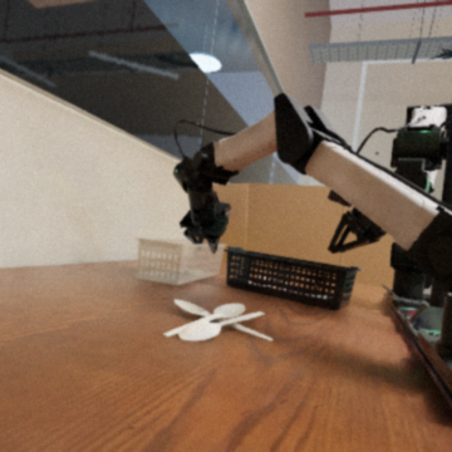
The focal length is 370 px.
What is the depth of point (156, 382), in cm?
31.0
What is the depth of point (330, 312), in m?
0.737
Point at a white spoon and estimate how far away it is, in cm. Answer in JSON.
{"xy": [185, 334], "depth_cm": 43.6}
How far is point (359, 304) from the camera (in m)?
0.885
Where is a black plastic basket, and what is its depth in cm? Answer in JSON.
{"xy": [309, 266], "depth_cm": 77.1}
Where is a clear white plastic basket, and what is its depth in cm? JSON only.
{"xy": [181, 264], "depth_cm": 79.5}
